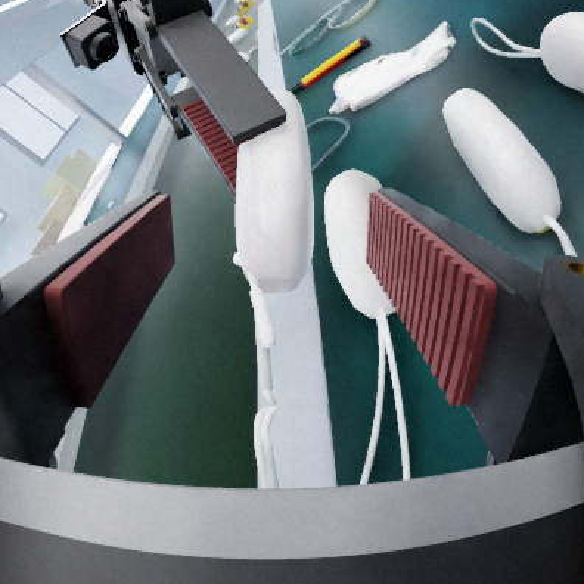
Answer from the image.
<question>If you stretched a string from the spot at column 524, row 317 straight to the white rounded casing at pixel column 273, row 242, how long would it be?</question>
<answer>0.105 meters.</answer>
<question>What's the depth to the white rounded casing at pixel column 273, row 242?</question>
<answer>0.145 meters.</answer>
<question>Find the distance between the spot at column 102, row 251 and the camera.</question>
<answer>0.067 meters.</answer>
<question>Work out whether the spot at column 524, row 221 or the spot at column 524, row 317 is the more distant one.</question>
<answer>The spot at column 524, row 221.</answer>
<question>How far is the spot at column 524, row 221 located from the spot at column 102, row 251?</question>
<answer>0.159 meters.</answer>
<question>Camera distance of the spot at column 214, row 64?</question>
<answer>0.150 meters.</answer>
